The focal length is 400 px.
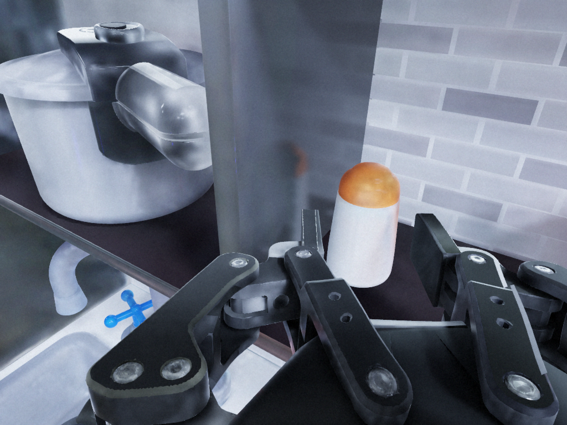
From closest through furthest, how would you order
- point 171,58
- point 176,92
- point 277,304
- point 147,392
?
point 147,392, point 277,304, point 176,92, point 171,58

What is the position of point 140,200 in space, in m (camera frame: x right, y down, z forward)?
(-0.084, -0.007, 0.234)

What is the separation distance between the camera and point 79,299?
0.33 meters

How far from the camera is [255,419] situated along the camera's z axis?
0.229 feet

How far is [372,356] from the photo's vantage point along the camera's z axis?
7.5 centimetres

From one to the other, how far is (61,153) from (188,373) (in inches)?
7.20

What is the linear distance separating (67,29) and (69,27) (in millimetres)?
148

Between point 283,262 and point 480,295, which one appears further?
point 283,262

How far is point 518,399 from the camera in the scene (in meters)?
0.07

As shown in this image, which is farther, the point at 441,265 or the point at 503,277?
the point at 441,265

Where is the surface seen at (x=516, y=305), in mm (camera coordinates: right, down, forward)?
(55, 22, 93)

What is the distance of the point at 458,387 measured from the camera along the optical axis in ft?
0.25

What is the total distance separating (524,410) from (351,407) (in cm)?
2.9

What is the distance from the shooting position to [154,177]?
0.23 m

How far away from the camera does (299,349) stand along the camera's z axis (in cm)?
9.2

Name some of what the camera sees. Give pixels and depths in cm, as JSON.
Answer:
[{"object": "white shaker", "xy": [354, 260], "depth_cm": 19.1}, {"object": "blue cross-shaped tap handle", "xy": [110, 322], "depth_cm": 37.2}, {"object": "faucet", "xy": [66, 297], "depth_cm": 31.8}]

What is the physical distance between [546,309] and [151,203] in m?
0.20

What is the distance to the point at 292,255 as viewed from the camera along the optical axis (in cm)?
12.2
